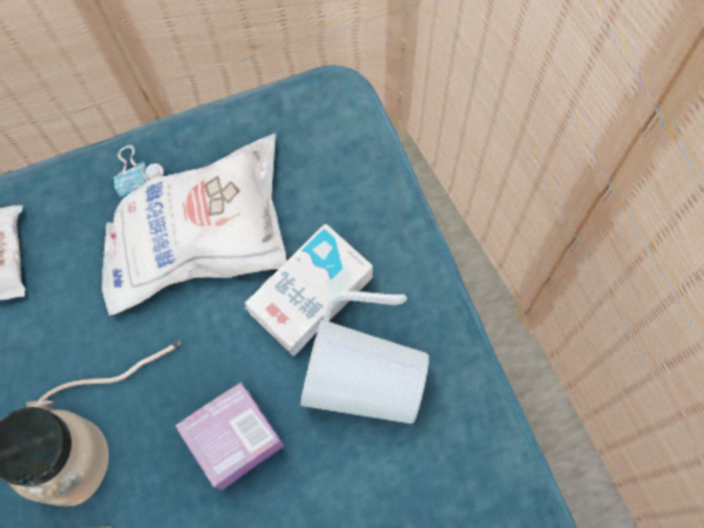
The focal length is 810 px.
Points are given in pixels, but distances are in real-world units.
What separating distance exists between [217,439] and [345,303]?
18.1 centimetres

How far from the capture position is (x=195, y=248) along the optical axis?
0.790 metres

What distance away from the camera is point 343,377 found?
707mm

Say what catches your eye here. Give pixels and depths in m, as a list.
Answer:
- jar (80,477): 0.706 m
- purple box (224,432): 0.725 m
- light blue cup (382,371): 0.711 m
- blue binder clip (128,184): 0.843 m

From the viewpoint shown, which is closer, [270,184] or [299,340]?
[299,340]

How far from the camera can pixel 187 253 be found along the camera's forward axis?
0.792m

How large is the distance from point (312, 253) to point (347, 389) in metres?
0.146

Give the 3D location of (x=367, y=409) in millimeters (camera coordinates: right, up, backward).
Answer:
(14, -129, -719)

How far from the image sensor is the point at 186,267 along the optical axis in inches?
31.29

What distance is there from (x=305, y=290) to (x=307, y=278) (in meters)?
0.012

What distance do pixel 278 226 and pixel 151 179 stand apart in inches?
5.40

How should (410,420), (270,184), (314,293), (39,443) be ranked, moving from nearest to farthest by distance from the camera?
(39,443) → (410,420) → (314,293) → (270,184)

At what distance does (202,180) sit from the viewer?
32.10 inches

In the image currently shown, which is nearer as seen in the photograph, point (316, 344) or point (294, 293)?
point (316, 344)

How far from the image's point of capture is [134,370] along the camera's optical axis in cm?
78.4

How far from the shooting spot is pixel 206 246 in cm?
79.1

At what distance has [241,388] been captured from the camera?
0.738 m

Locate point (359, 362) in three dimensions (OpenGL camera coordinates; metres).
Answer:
(0.007, -0.086, -0.711)
